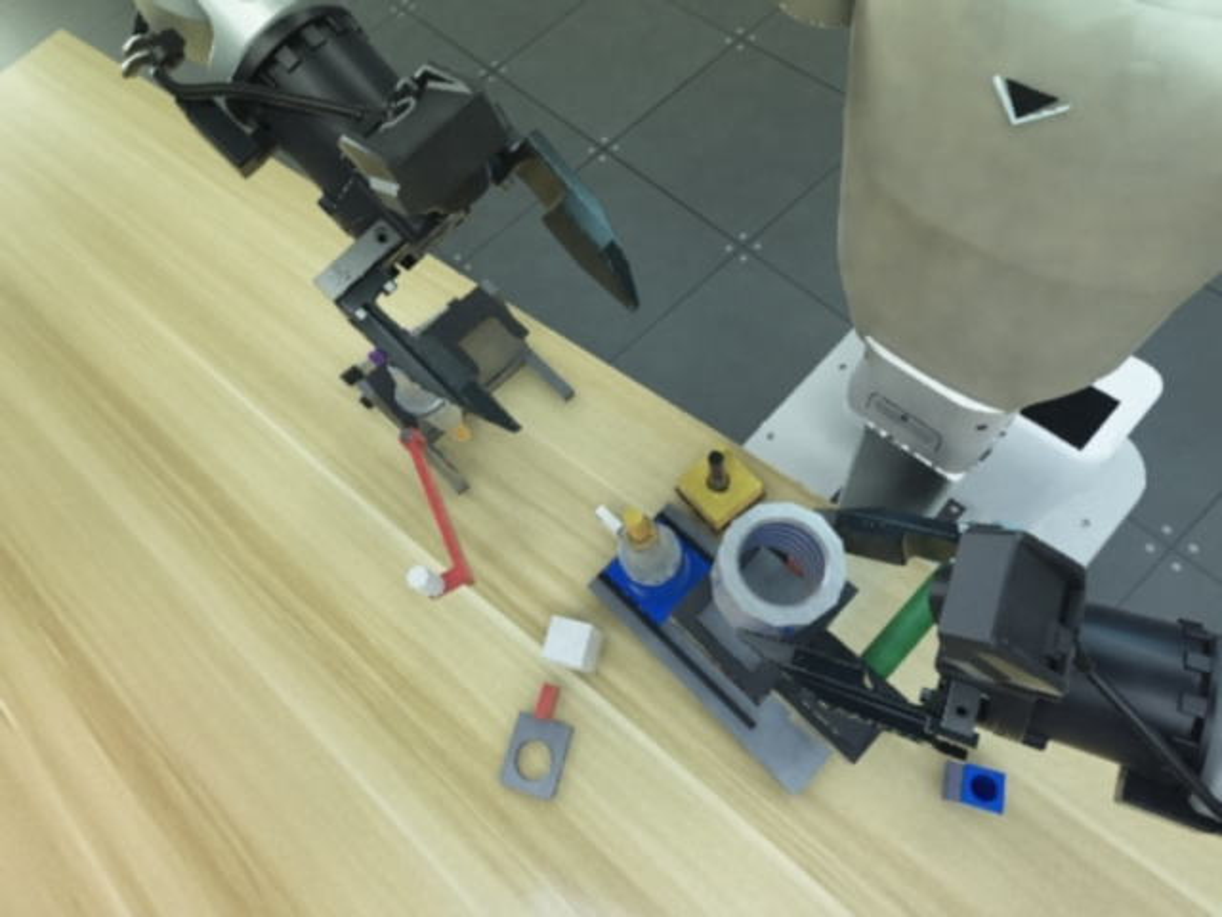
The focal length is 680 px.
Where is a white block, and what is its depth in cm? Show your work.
Location: (560, 644)
Opposite edges: (566, 666), (579, 621)
Size in pixels = sqrt((579 - 566)^2 + (666 - 621)^2) = 47 px
Real size: about 3.3 cm
Distance = focal length * real size / size in pixels = 680 * 3.3 / 47 = 47.7 cm
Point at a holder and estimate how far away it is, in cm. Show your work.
Location: (646, 564)
Opposite edges: (635, 580), (662, 525)
Size in pixels = sqrt((662 - 635)^2 + (580 - 525)^2) = 61 px
Real size: about 4.4 cm
Distance = focal length * real size / size in pixels = 680 * 4.4 / 61 = 49.0 cm
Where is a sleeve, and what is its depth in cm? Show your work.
Location: (829, 579)
Opposite edges: (755, 631), (805, 508)
Size in pixels = sqrt((805 - 755)^2 + (631 - 508)^2) = 133 px
Real size: about 5.2 cm
Distance = focal length * real size / size in pixels = 680 * 5.2 / 133 = 26.6 cm
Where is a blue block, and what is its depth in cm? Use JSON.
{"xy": [967, 782], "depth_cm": 41.7}
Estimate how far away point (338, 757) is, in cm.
54.1
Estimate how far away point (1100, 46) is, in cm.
26.3
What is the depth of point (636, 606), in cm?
52.8
